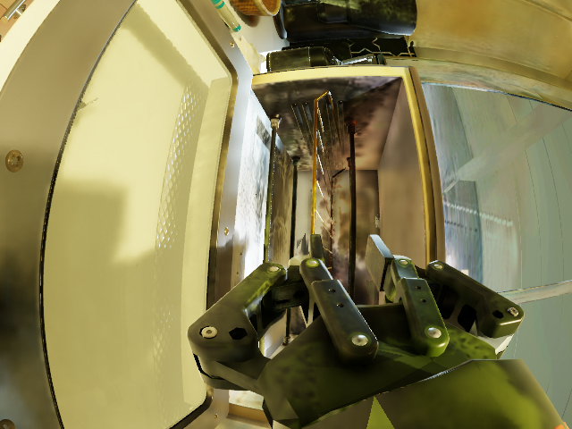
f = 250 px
Input: For this image, determine the depth of the spot at pixel (376, 139). Roughly is fine. Tell me briefly.
Output: Along the camera's viewing axis, the spot at pixel (376, 139) is 36 cm out.
Input: How far from the camera would you say the spot at pixel (22, 241) is? Roughly is fine. Tell me briefly.
Output: Looking through the camera, the spot at pixel (22, 241) is about 5 cm away.
Input: Could you tell me how far apart the spot at pixel (445, 336) and the spot at pixel (514, 71) really are? Roughly is fine. Tell me briefly.
Output: From the spot at pixel (445, 336) to the spot at pixel (514, 71) it is 113 cm.
Input: Quick one: the spot at pixel (445, 336) nearer the lens than the spot at pixel (352, 241)?
Output: Yes
